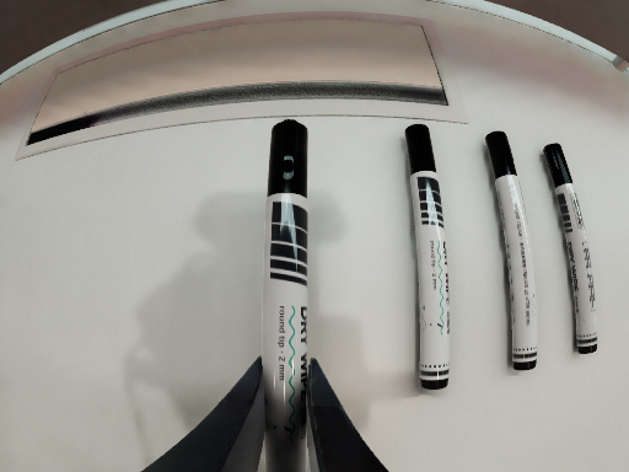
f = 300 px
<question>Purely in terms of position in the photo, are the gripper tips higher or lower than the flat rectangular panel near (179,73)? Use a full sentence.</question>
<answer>The gripper tips are lower in the photo.</answer>
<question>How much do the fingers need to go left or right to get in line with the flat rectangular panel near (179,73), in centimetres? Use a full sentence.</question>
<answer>To be in line with the flat rectangular panel near (179,73), the fingertips should slide 9.1 centimetres to the left.</answer>
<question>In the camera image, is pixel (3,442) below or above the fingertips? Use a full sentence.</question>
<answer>Pixel (3,442) appears below the fingertips in the camera image.</answer>
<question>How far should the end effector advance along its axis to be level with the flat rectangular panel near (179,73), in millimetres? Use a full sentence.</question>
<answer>The forward distance from the fingertips along the gripper's pointing direction to the flat rectangular panel near (179,73) is 145 millimetres.</answer>
